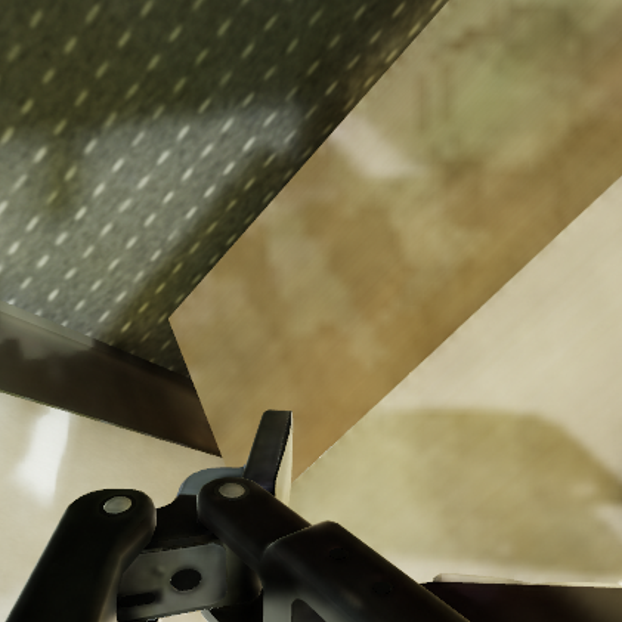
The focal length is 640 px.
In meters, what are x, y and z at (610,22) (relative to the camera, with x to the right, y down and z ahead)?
(0.173, -0.163, 0.375)

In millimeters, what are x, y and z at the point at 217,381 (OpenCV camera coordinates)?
(-69, 55, 478)

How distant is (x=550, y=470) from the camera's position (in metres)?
0.174

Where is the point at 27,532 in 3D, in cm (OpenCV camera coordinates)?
(-18.4, 14.5, 41.2)

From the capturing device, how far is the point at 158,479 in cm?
55.2

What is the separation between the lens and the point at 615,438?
0.546 ft

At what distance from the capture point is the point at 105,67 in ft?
1.624

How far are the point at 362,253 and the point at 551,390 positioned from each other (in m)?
0.259

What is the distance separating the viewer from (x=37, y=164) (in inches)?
20.38

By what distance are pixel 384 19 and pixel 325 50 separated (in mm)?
56

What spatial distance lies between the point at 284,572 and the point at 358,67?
1.772 feet

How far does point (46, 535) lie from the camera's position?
0.421m

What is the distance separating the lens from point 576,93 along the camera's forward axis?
14.58 inches

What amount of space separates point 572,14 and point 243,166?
0.954ft

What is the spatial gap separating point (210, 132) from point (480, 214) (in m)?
0.268

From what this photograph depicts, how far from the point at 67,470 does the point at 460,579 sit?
1.468ft

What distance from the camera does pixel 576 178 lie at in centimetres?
34.7

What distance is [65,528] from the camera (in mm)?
99
